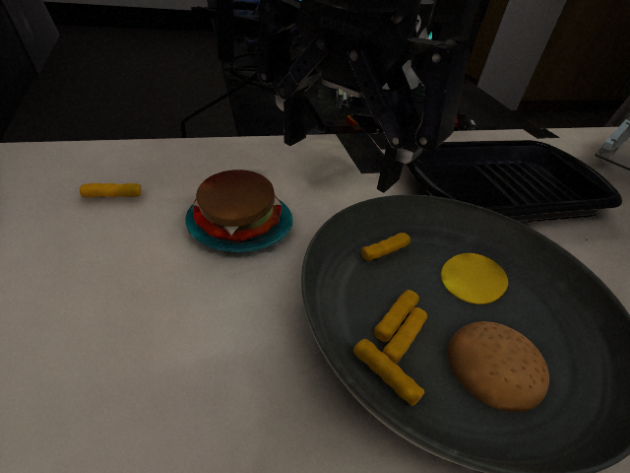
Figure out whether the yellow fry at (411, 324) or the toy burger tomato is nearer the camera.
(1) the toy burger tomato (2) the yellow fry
2
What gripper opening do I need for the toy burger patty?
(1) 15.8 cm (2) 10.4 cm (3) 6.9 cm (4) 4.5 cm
3
